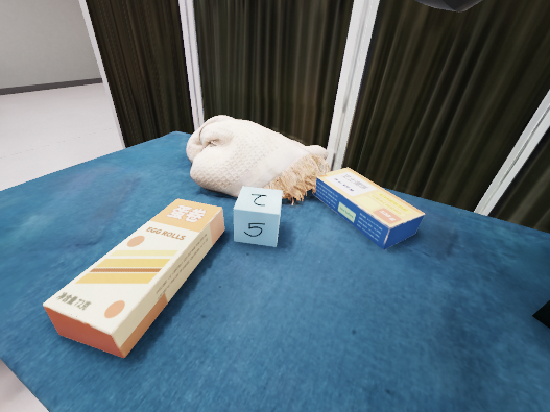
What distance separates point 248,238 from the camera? 41.1 centimeters
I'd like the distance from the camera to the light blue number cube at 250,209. 38.1 centimeters
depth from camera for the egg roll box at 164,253 32.1 centimeters
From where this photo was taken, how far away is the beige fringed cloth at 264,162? 49.9 centimeters
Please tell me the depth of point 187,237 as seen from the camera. 34.9 centimeters
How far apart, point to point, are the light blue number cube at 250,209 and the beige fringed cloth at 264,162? 15.0 centimeters
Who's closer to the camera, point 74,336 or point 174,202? point 74,336
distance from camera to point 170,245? 33.4 centimeters
